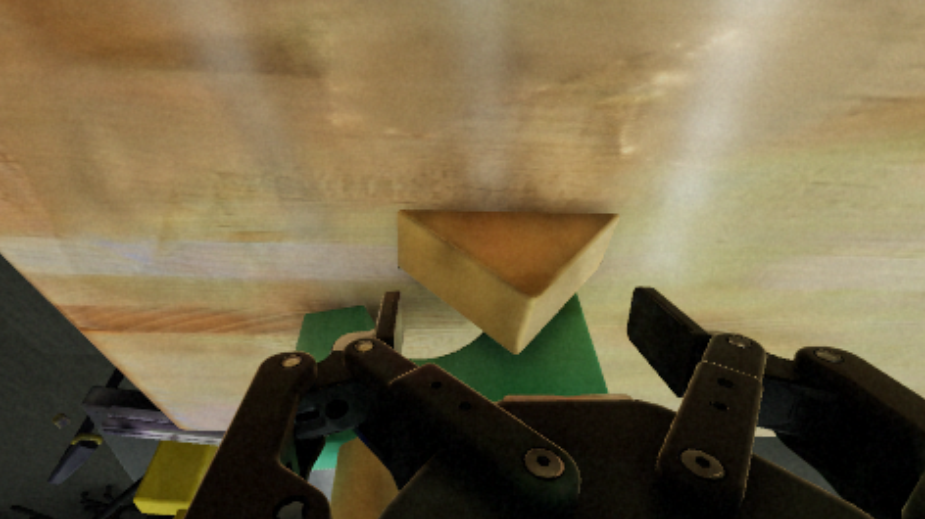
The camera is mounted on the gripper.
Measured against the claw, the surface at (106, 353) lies left.
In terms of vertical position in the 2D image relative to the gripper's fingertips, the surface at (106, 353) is further down.
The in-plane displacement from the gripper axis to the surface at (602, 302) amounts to 64 millimeters to the right and 31 millimeters down.
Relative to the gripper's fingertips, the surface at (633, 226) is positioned 62 millimeters to the right, 21 millimeters up and 32 millimeters forward.
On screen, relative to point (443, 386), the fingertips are higher.
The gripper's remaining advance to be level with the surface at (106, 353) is 76 millimeters.
